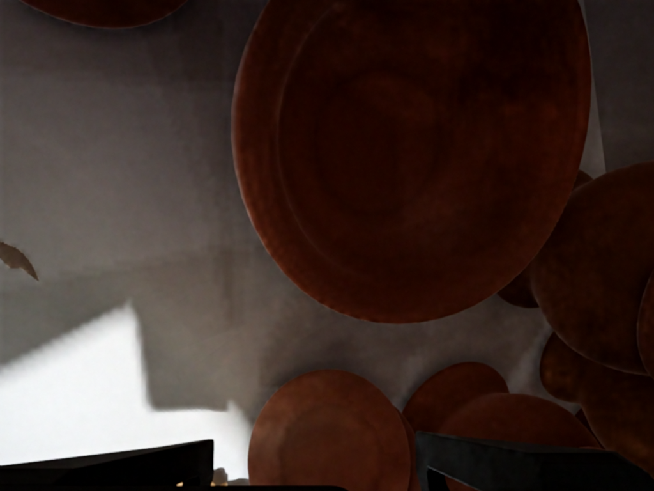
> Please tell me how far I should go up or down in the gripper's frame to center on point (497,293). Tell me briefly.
It's 56 mm up in the gripper's frame.
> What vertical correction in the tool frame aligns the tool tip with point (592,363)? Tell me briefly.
About 17 mm up.
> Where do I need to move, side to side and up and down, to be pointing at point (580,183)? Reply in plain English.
123 mm to the right and 108 mm up to line up with point (580,183).
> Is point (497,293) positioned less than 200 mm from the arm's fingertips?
yes
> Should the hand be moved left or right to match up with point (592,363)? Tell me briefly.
Right, I think.
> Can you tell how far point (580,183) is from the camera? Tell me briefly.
Approximately 163 mm.
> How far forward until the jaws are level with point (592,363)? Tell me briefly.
61 mm forward.
